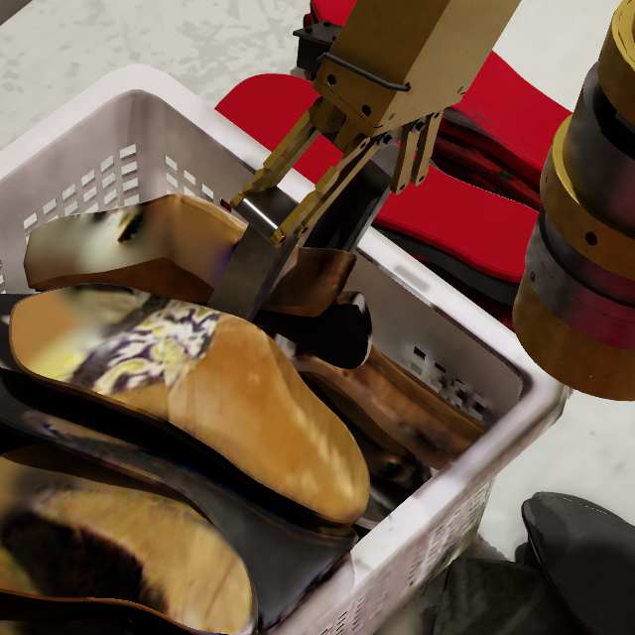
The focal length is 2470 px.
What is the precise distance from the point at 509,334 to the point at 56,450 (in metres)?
0.266

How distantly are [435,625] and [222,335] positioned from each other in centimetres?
25.8

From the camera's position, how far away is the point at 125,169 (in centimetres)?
157.4

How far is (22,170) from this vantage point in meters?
1.387

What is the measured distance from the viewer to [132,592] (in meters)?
1.166

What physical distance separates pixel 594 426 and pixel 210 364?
350 mm

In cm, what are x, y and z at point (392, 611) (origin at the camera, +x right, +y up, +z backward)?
(4.2, -16.4, -137.5)

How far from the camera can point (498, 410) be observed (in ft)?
4.393

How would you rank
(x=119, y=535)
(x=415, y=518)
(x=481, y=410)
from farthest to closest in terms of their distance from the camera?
(x=481, y=410)
(x=415, y=518)
(x=119, y=535)

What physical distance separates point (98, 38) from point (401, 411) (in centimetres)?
44.9

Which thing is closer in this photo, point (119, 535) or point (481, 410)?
point (119, 535)

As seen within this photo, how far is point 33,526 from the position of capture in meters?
1.181

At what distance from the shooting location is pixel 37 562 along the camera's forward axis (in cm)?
117.4

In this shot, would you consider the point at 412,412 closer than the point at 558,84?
Yes

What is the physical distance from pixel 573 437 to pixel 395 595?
16.8 centimetres

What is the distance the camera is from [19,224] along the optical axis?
141.2 centimetres

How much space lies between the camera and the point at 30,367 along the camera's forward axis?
119.5cm

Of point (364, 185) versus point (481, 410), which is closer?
point (364, 185)

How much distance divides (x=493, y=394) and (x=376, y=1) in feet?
0.931

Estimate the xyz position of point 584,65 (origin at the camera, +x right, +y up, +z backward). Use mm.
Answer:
(177, 166, -1632)

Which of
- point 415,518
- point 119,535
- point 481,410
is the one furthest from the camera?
point 481,410

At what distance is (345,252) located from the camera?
4.064 ft

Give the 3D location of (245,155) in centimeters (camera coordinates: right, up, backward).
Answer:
(-4.0, 9.1, -139.1)
